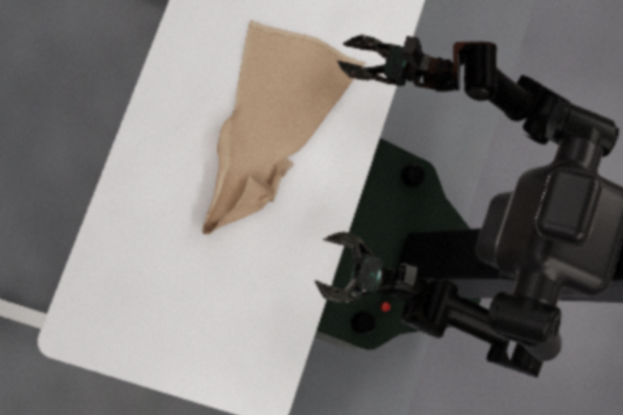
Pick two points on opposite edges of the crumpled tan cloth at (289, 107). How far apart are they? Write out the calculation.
True size ≈ 44.3 cm
Edge pixels: (263, 208), (309, 36)
Size in pixels = √((309 − 263)² + (208 − 36)²) = 178 px
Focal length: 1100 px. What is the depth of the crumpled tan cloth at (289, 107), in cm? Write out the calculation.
Distance from the camera = focal length × true size ÷ size in pixels = 1100 × 44.3 ÷ 178 = 273.8 cm
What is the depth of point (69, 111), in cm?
314.0
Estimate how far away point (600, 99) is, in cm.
415.2
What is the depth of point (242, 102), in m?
2.57
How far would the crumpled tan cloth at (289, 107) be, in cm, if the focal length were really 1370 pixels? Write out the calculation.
Distance from the camera = focal length × true size ÷ size in pixels = 1370 × 44.3 ÷ 178 = 341.0 cm
